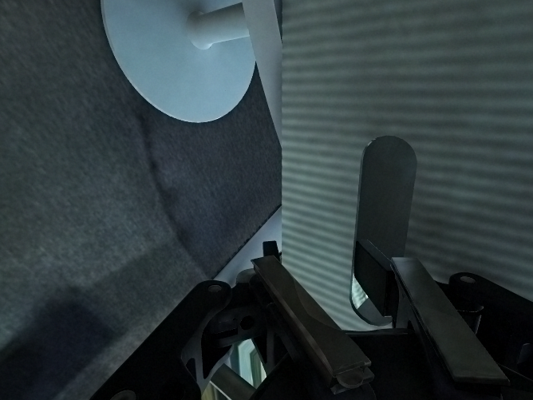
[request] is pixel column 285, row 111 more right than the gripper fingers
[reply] no
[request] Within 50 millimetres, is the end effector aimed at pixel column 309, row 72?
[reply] no
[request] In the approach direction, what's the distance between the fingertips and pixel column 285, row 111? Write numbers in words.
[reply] nineteen millimetres
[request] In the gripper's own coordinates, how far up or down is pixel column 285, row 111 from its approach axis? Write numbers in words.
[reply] seventy-six millimetres up
